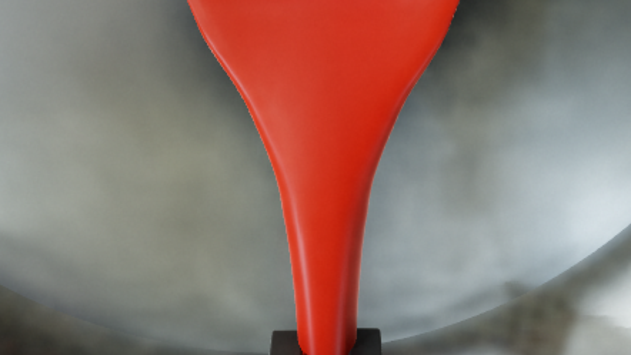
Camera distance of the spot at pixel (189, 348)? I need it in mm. About 208 millimetres.
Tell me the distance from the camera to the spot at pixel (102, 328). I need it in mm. About 203 millimetres.
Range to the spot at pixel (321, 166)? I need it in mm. About 123 millimetres.
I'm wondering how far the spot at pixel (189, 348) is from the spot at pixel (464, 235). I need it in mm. About 94 millimetres.
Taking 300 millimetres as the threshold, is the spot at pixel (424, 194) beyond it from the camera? No.
